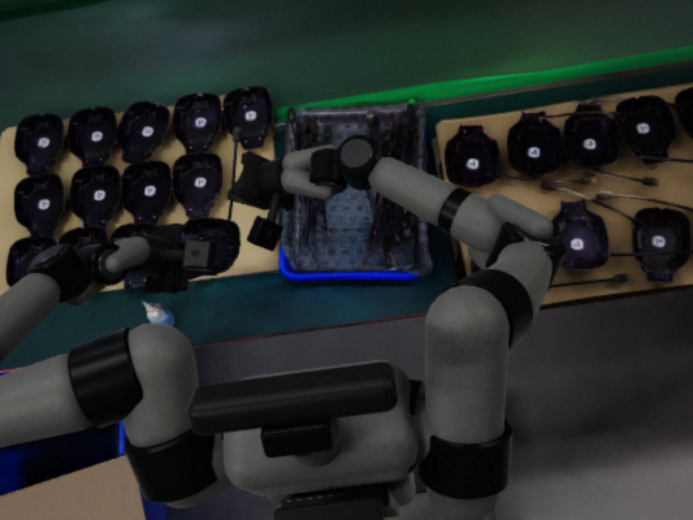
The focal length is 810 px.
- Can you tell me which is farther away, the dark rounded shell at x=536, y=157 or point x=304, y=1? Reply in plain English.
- In terms of distance to the camera, between the dark rounded shell at x=536, y=157 and point x=304, y=1 the larger belongs to point x=304, y=1.
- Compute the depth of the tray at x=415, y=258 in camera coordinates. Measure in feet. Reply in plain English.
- The tray at x=415, y=258 sits 4.6 ft from the camera.
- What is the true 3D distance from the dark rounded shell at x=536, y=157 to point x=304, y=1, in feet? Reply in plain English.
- From the dark rounded shell at x=536, y=157 to point x=304, y=1 it is 2.0 ft.
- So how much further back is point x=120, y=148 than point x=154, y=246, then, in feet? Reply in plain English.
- Measured from the camera, point x=120, y=148 sits behind point x=154, y=246 by 1.3 ft.
